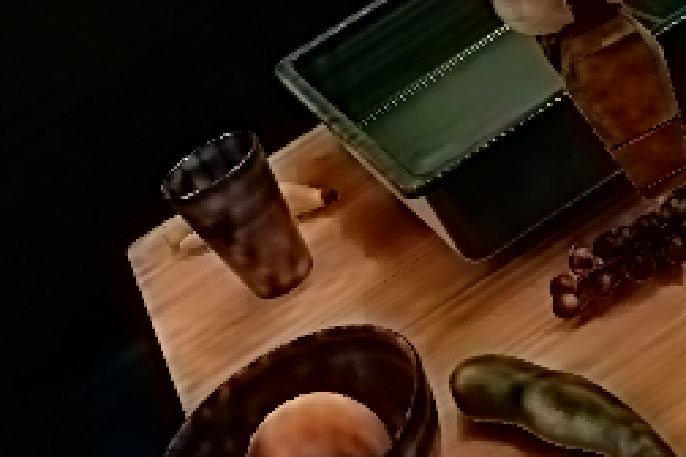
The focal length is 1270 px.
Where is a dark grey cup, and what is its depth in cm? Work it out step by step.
Position in the image: (246, 194)
Edges: (193, 149), (309, 274)
Span in pixels = sqrt((309 - 193)^2 + (274 - 149)^2) = 171 px
Actual span ≈ 11.6 cm
Distance from the camera = focal length * actual span / span in pixels = 1270 * 11.6 / 171 = 86.2 cm
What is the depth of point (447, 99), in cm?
99.1
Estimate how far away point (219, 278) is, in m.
0.936
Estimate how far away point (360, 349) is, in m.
0.648
